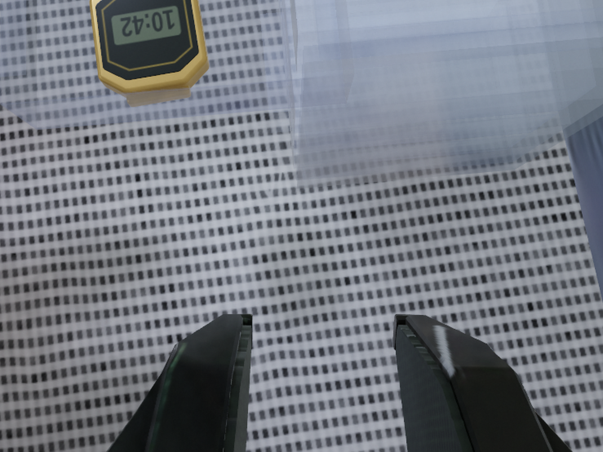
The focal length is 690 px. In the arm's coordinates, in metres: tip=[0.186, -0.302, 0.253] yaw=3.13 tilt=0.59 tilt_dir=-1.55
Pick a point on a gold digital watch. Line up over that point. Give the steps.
Gold digital watch: at (164, 44)
Where the gripper would land: (303, 317)
Error right in the picture ≈ -0.045 m
Error up in the picture ≈ 0.074 m
Picture right, in the arm's axes = (cos(yaw), sin(yaw)) = (cos(3.13), sin(3.13)) = (-1.000, 0.012)
Picture up, in the arm's axes = (-sin(yaw), cos(yaw)) = (-0.012, -1.000)
Move = error right × picture right + error up × picture up = -0.045 × (-1.000, 0.012) + 0.074 × (-0.012, -1.000) = (0.044, -0.075) m
Target = tip + move = (0.186, -0.302) + (0.044, -0.075) = (0.230, -0.377) m
Distance to move = √(0.044² + (-0.075)²) = 0.087 m
Lined up before the move (within 0.02 m)? 0.087 ≥ 0.02, so no
